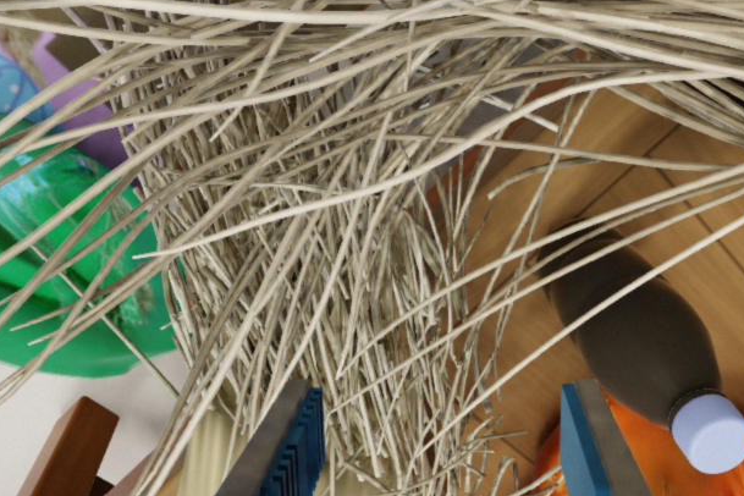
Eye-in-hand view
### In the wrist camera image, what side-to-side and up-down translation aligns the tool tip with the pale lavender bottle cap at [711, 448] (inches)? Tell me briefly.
Just 4.7 in right and 3.3 in down.

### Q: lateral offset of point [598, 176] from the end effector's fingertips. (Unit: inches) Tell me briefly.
It's 3.9 in right.

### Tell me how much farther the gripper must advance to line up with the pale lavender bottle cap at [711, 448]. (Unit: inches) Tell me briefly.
About 5.2 in along the axis.

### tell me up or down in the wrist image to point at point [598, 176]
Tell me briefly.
Up, in the camera frame.

